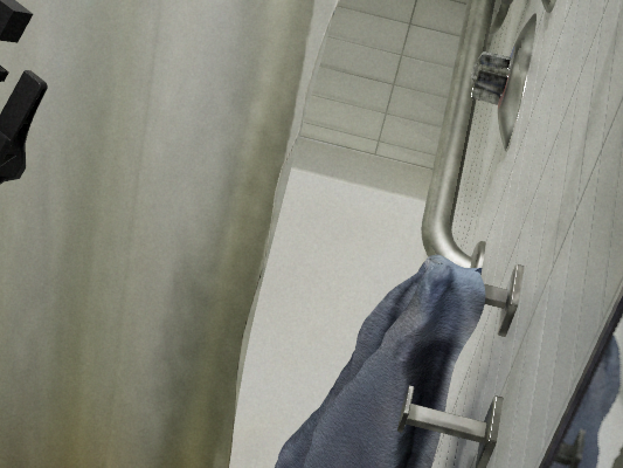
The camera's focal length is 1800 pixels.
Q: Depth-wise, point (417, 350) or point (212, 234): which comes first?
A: Point (417, 350).
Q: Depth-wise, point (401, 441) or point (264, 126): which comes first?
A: Point (401, 441).
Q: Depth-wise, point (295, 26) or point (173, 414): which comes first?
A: Point (295, 26).
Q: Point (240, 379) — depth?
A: 2.38 metres.
